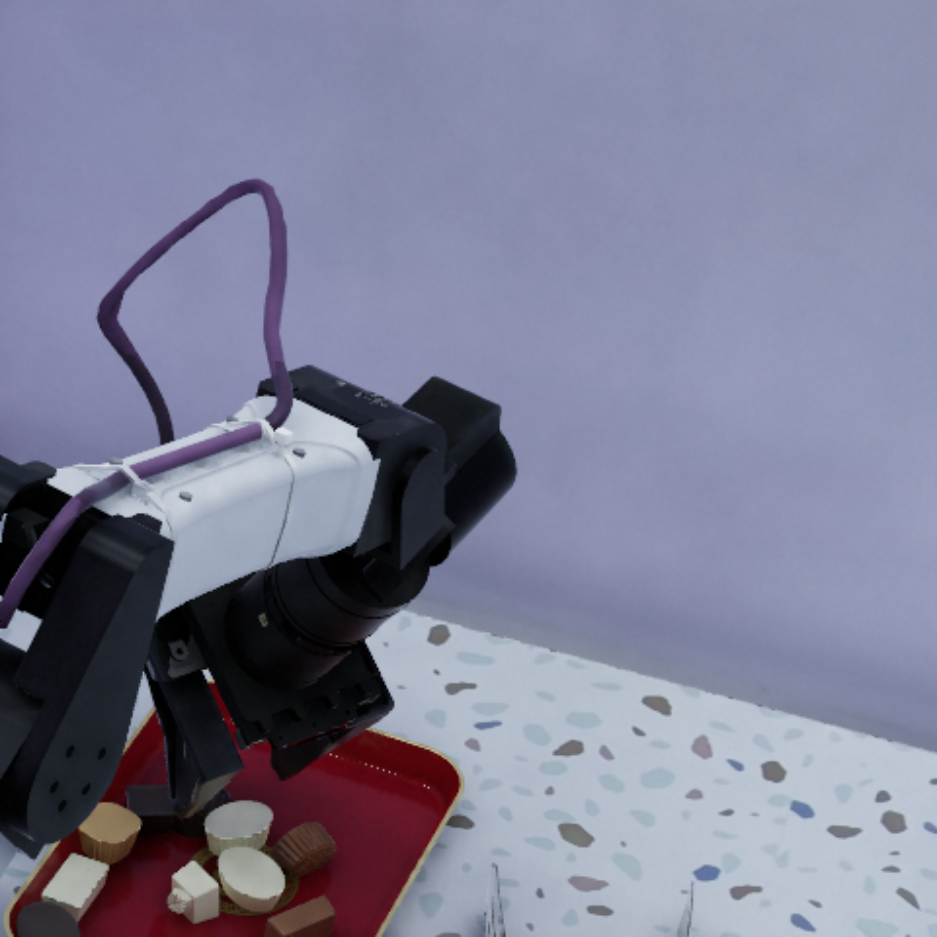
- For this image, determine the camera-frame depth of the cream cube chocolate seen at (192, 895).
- 169 centimetres
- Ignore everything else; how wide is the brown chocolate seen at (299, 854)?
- 3 centimetres
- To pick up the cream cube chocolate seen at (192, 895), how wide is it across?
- 3 centimetres
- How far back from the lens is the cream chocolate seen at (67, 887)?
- 169 centimetres
